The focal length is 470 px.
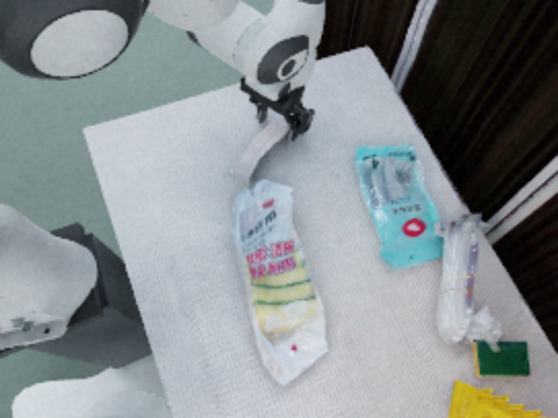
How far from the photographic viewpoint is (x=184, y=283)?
92.5cm

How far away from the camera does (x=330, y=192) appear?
3.199ft

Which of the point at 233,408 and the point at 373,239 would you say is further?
the point at 373,239

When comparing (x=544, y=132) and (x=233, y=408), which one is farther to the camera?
(x=233, y=408)

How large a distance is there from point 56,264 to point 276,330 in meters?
0.339

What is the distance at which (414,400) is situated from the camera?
82.8 centimetres

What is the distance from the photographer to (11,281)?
2.417 feet

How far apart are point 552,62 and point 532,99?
0.294 feet

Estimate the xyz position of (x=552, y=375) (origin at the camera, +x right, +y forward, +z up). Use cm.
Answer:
(51.9, 82.2, -31.7)

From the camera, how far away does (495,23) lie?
0.771 meters

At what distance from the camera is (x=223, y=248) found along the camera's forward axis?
944mm

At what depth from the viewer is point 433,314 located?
87.6cm

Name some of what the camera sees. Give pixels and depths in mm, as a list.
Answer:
- white tube (266, 134): 1000 mm

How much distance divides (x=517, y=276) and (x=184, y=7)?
3.181ft

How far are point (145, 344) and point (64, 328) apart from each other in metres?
0.427

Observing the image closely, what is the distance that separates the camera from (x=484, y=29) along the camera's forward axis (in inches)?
31.87

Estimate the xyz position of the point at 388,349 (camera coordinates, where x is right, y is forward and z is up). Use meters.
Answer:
(0.209, 0.861, -0.251)
